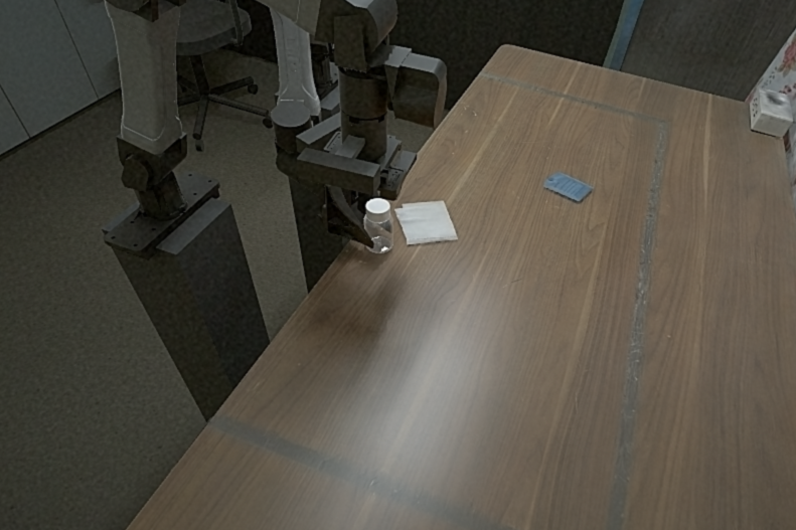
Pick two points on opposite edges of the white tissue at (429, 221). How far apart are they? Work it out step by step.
Physical size ≈ 8.9 cm
Opposite edges: (400, 224), (450, 219)
Size in the image = √((450 − 400)² + (224 − 219)²) = 50 px
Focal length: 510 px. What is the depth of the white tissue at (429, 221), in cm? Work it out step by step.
Distance from the camera = focal length × physical size / size in the image = 510 × 8.9 / 50 = 90.8 cm
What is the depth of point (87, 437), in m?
1.480
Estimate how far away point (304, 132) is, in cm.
73.2
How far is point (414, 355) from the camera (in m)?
0.705
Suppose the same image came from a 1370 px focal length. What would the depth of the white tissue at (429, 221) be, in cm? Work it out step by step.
Distance from the camera = focal length × physical size / size in the image = 1370 × 8.9 / 50 = 243.9 cm
